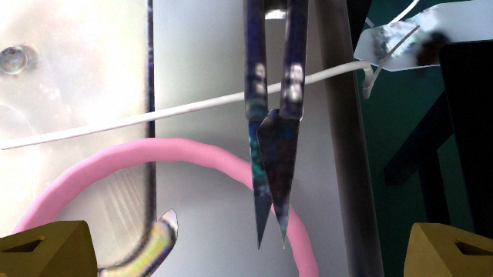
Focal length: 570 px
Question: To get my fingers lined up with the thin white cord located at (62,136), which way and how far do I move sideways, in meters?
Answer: About 0.108 meters to the left, I think.

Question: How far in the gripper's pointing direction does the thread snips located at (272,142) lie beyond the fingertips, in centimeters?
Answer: Approx. 5.0 centimeters.

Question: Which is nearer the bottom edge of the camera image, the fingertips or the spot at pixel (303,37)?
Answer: The fingertips are closer to the bottom edge than the spot at pixel (303,37).

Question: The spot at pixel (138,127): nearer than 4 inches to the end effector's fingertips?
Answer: no

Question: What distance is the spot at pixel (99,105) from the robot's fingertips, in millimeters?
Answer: Something like 243 millimeters.

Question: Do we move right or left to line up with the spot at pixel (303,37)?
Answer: Pretty sure it's right.

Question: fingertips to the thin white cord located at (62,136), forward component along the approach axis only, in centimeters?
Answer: 18.2 centimeters forward.

